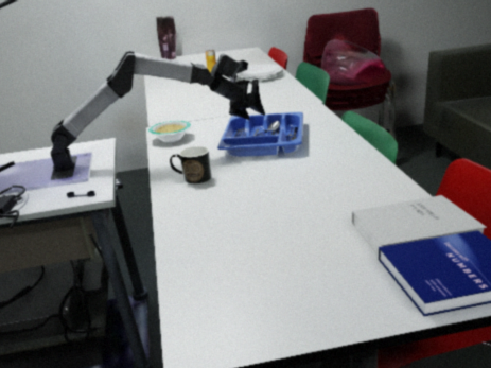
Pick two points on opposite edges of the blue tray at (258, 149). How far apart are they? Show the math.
Real size ≈ 28.2 cm
Edge pixels: (221, 137), (303, 132)
Size in pixels = √((303 − 221)² + (137 − 132)²) = 82 px
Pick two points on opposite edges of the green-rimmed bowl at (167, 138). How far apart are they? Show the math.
Real size ≈ 14.2 cm
Edge pixels: (149, 133), (187, 129)
Size in pixels = √((187 − 149)² + (133 − 129)²) = 38 px
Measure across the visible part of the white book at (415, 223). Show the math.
Real size ≈ 25.6 cm
Edge pixels: (360, 233), (468, 214)
Size in pixels = √((468 − 360)² + (233 − 214)²) = 110 px
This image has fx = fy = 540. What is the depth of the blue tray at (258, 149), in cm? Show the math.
Distance = focal length × real size / size in pixels = 540 × 28.2 / 82 = 185.7 cm
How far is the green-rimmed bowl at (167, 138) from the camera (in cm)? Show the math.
Distance = focal length × real size / size in pixels = 540 × 14.2 / 38 = 201.8 cm
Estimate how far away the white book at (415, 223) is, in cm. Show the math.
Distance = focal length × real size / size in pixels = 540 × 25.6 / 110 = 125.7 cm
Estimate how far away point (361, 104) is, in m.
3.294
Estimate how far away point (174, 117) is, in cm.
229.4
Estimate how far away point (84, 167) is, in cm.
177.5
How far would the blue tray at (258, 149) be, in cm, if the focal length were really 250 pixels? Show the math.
Distance = focal length × real size / size in pixels = 250 × 28.2 / 82 = 86.0 cm
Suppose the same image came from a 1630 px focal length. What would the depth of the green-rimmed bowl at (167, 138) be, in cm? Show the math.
Distance = focal length × real size / size in pixels = 1630 × 14.2 / 38 = 609.1 cm
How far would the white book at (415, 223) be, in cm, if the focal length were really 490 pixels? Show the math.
Distance = focal length × real size / size in pixels = 490 × 25.6 / 110 = 114.0 cm
